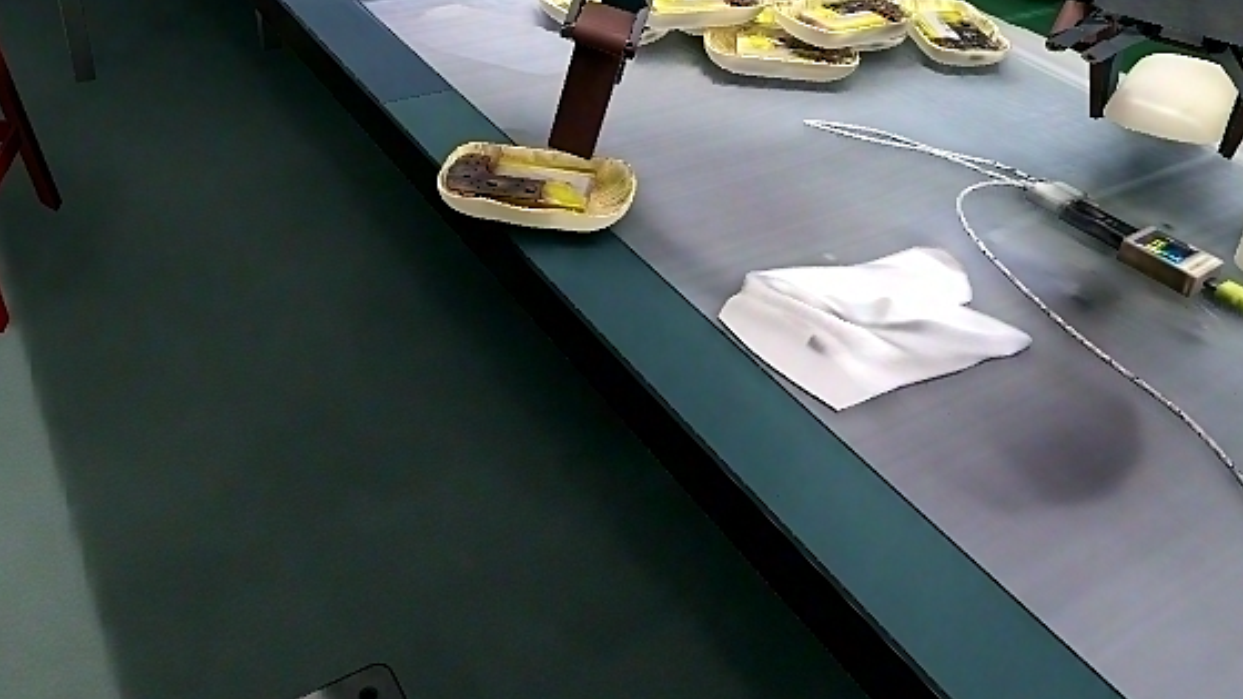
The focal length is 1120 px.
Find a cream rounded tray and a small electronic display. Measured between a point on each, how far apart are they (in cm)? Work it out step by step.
Cream rounded tray: at (507, 191), depth ≈ 54.9 cm
Small electronic display: at (1175, 260), depth ≈ 53.5 cm
Gap in the image plane ≈ 32.2 cm
Depth gap = 54.9 - 53.5 = 1.4 cm
Straight-line distance = √(gap in the image plane² + depth gap²) = √(32.2² + 1.4²) = 32.2 cm
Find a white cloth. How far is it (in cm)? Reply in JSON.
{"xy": [835, 338], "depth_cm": 48.2}
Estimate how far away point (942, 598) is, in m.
0.374
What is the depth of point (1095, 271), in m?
0.546
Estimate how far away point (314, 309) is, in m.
1.725
